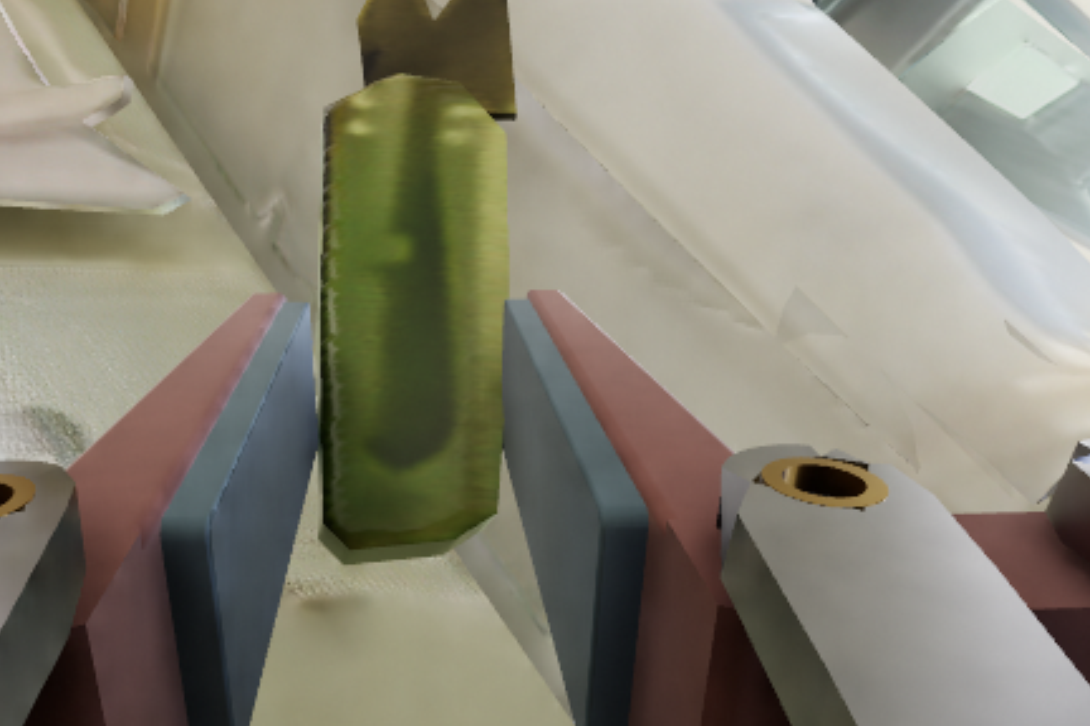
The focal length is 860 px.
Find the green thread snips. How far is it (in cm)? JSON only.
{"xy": [450, 89], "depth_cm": 13.0}
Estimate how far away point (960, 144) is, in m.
0.230
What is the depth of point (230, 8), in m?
0.378
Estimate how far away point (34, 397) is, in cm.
24.0
